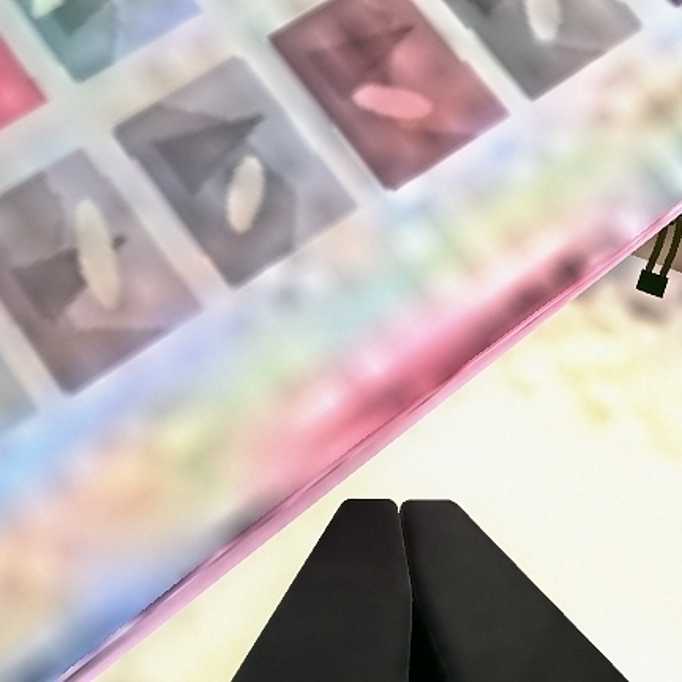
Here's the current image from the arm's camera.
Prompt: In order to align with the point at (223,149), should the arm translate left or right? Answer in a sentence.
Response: To reach the point at (223,149), the hand has to go left.

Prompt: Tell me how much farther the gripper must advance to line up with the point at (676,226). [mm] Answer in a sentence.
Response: Ignoring sideways offset, the point at (676,226) is ahead of the fingertips along the gripper's axis by 41 mm.

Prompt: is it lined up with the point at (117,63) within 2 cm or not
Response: No

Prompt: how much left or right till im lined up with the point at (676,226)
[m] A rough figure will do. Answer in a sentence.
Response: The arm's lateral step to align the jaws with the point at (676,226) is 0.03 m right.

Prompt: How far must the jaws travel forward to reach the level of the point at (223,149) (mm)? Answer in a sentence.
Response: The axial distance from the jaws to the point at (223,149) is 9 mm.

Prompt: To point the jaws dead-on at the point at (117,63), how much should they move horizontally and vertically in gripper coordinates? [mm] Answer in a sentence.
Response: Aligning the claw with the point at (117,63) in gripper coordinates takes 21 mm left and 36 mm up.

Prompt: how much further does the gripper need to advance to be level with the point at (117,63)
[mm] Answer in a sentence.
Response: To be level with the point at (117,63), the gripper must still advance 13 mm.

